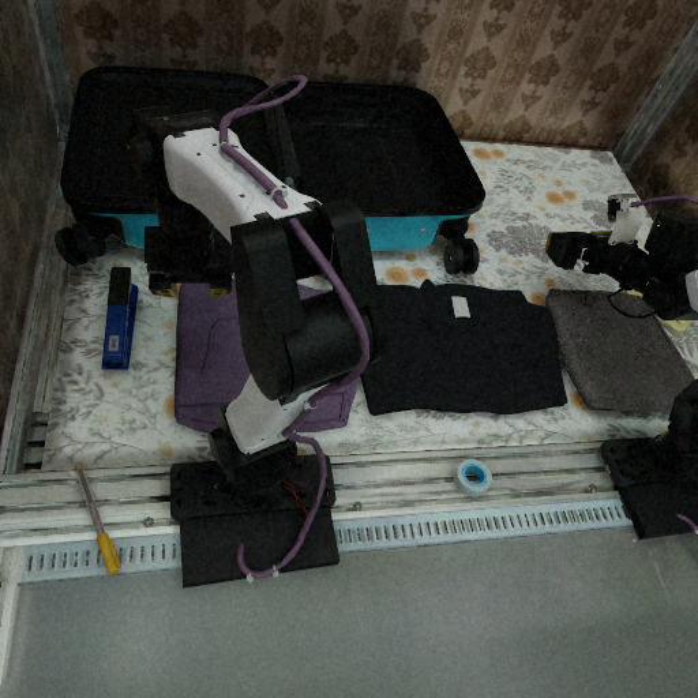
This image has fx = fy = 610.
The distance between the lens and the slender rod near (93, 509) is 71.5 centimetres.
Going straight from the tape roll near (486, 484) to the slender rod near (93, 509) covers 49.5 centimetres.
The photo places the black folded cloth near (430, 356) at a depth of 93.8 centimetres.
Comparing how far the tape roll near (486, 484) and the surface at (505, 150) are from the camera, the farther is the surface at (505, 150).
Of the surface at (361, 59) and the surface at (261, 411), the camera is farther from the surface at (361, 59).
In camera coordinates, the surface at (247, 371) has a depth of 86.9 centimetres.
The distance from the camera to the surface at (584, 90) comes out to 129.5 centimetres.
